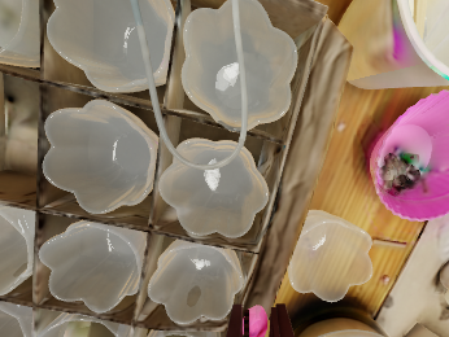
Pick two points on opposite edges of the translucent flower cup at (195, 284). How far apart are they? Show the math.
Physical span ≈ 5.0 cm
Opposite edges: (151, 276), (237, 292)
Apparent span = √((237 - 151)² + (292 - 276)²) = 87 px
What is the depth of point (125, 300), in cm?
16.2
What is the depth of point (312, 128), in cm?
11.7
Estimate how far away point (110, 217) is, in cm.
13.8
